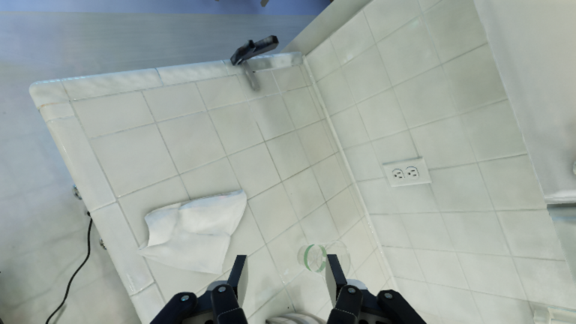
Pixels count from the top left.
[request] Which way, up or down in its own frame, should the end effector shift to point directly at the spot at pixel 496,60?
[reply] up
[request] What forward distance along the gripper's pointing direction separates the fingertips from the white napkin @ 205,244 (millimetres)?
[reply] 293
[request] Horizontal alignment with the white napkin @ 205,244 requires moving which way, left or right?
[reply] left
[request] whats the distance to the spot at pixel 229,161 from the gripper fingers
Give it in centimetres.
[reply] 41.3
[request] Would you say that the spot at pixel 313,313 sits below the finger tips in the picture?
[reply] yes
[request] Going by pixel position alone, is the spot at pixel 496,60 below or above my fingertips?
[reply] above
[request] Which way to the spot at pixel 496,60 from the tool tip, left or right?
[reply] right
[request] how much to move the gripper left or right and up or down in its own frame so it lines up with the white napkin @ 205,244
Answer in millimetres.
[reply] left: 165, then down: 141
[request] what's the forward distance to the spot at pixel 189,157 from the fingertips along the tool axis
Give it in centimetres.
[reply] 34.3
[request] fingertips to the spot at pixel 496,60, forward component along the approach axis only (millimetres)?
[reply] 66
